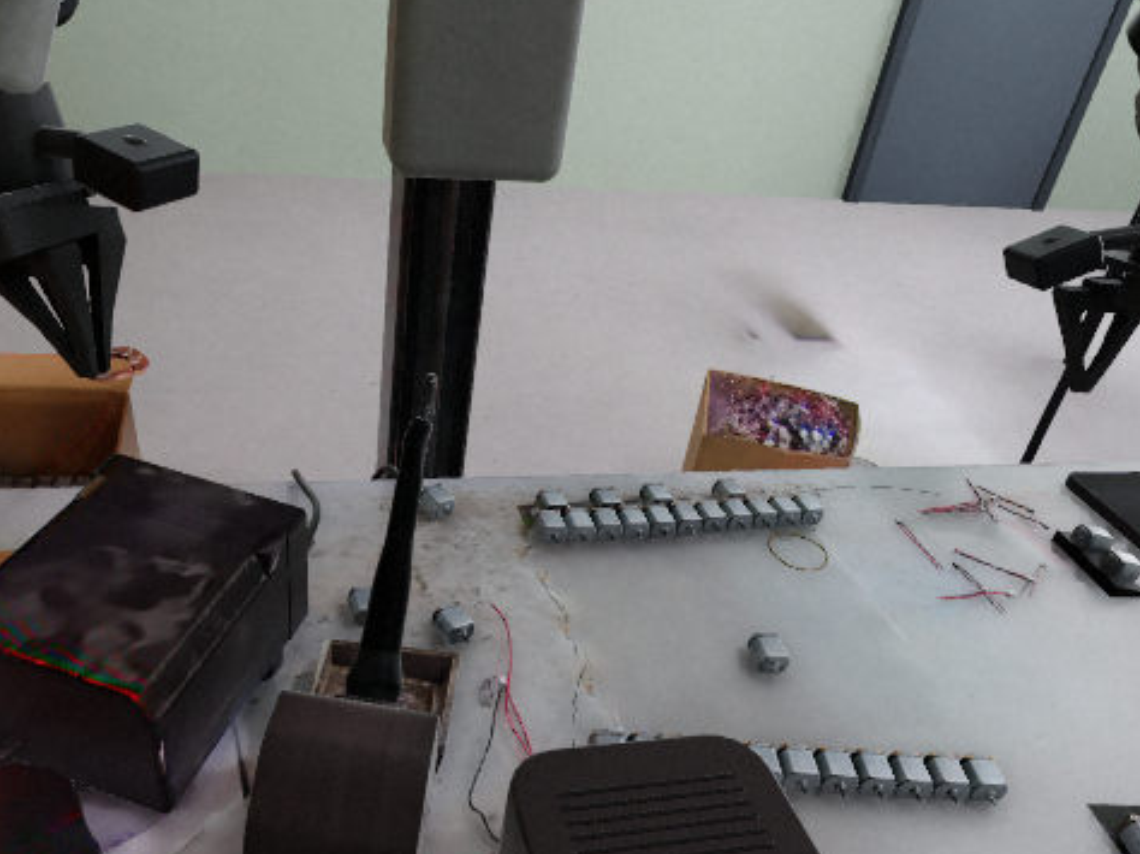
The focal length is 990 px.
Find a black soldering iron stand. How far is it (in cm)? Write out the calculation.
Location: (321, 847)
Endpoints: (255, 770), (430, 802)
Apparent span = √((430 − 255)² + (802 − 770)²) = 178 px
True span ≈ 6.9 cm
Distance from the camera = focal length × true span / apparent span = 990 × 6.9 / 178 = 38.4 cm
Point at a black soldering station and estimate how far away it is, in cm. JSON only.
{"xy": [102, 638], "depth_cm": 43.3}
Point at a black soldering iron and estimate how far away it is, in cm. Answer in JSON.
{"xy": [381, 672], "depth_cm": 44.3}
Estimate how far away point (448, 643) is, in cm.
56.8
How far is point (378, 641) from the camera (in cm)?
44.8
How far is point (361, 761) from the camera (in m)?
0.39
